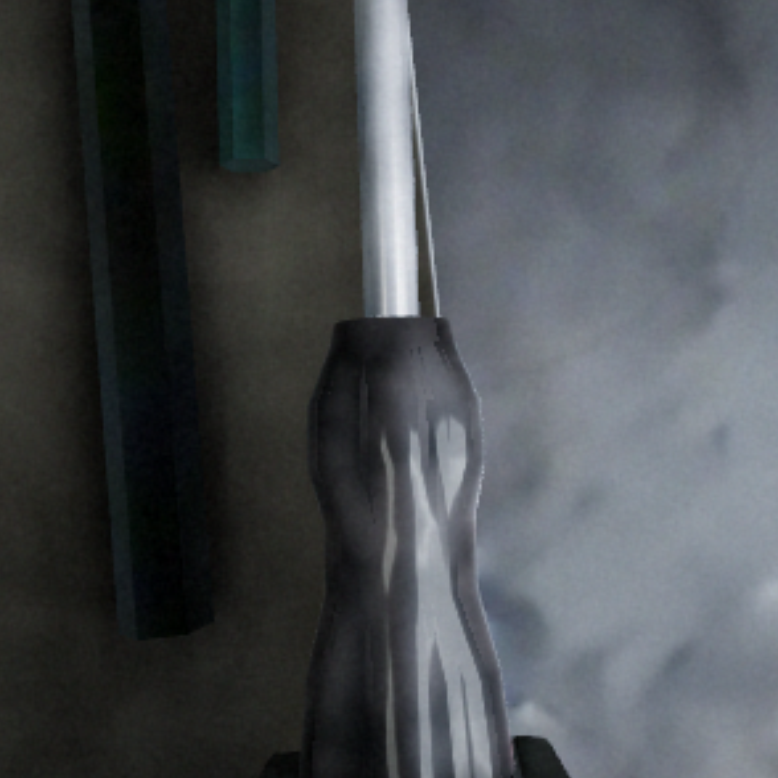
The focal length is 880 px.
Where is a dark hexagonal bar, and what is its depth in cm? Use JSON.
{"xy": [168, 575], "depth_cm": 10.9}
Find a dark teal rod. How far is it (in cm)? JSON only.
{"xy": [242, 43], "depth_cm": 11.6}
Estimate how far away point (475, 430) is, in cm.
8.7
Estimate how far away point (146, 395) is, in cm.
10.9
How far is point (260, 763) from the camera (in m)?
0.120
